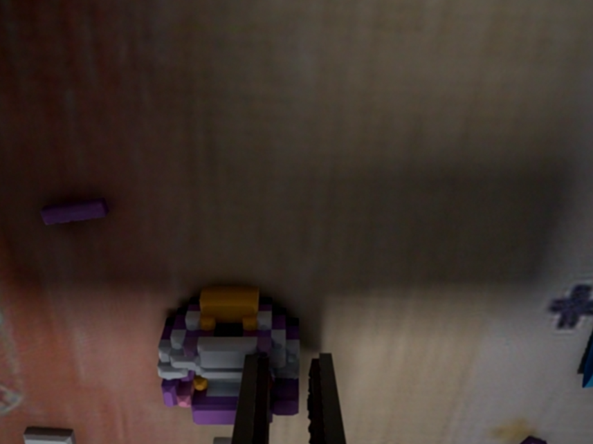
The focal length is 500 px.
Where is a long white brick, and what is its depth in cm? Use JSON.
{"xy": [66, 436], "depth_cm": 17.8}
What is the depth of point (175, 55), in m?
0.113
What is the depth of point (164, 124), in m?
0.121
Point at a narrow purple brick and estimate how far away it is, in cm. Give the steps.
Location: (57, 212)
Opposite edges: (41, 215), (107, 206)
Apparent span = √((107 - 41)² + (215 - 206)²) = 67 px
True span ≈ 1.6 cm
Distance = focal length · true span / apparent span = 500 · 1.6 / 67 = 11.9 cm
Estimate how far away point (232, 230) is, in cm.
13.7
